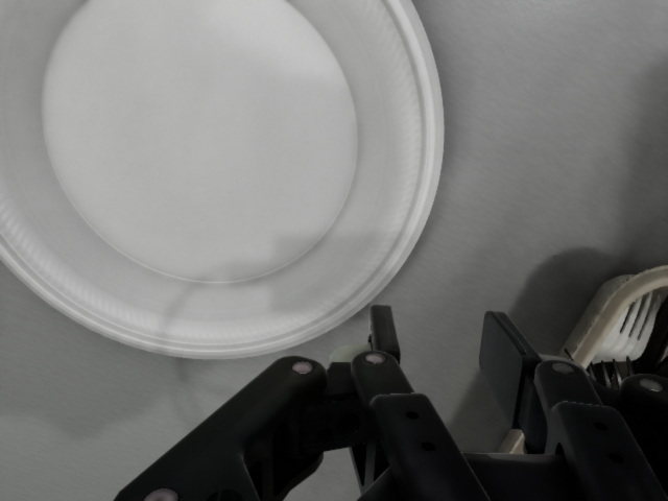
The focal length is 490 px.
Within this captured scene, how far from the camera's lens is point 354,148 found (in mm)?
243

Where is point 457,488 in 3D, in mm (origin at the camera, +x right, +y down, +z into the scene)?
(19, 37, 76)

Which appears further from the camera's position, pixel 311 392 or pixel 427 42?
pixel 427 42

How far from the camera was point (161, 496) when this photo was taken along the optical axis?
7.8cm

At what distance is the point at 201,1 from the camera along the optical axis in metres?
0.217

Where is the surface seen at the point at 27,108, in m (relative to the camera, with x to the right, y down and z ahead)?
(-0.144, -0.067, 0.231)

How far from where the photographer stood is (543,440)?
0.124 m

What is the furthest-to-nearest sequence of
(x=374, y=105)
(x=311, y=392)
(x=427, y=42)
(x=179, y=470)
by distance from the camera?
(x=374, y=105) → (x=427, y=42) → (x=311, y=392) → (x=179, y=470)

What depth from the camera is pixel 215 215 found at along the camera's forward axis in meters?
0.257

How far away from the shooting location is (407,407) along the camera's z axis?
0.317 ft

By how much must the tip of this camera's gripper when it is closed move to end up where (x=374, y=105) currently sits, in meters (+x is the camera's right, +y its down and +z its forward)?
(-0.016, -0.095, 0.055)

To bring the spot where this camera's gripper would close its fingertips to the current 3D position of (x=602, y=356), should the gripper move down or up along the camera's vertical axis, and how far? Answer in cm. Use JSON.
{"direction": "down", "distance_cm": 3.1}

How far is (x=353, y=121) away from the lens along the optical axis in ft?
0.779

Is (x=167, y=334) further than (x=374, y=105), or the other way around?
(x=167, y=334)

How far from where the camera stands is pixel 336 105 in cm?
23.5

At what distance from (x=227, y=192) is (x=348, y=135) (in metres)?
0.069

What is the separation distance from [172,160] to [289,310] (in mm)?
97

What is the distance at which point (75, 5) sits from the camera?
21.6 centimetres

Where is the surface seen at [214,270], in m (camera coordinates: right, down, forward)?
(-0.066, 0.011, 0.270)

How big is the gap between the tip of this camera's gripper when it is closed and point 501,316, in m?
0.024

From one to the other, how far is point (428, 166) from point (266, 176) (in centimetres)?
8.2

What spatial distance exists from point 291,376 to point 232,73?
165 millimetres

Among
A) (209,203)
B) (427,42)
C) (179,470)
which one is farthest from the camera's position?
(209,203)

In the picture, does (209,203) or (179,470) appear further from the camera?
(209,203)

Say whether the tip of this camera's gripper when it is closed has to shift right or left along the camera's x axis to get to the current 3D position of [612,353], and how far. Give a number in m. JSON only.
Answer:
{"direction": "right", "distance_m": 0.117}

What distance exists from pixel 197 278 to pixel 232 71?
4.39 inches

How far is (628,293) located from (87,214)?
0.267 m
